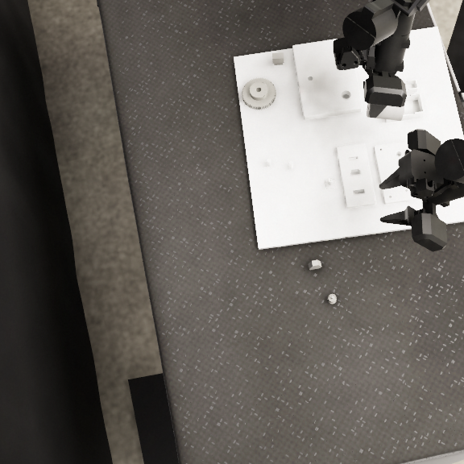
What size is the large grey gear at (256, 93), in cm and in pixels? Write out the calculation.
True size ≈ 6.3 cm
Edge pixels: (241, 93), (276, 93)
Apparent size = 276 - 241 = 35 px
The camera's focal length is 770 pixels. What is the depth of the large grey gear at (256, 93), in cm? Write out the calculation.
Distance = focal length × true size / apparent size = 770 × 6.3 / 35 = 138.6 cm
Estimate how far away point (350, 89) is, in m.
1.386
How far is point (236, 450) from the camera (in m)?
1.217
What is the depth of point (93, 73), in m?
2.397
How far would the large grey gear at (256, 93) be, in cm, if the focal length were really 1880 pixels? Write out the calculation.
Distance = focal length × true size / apparent size = 1880 × 6.3 / 35 = 338.4 cm
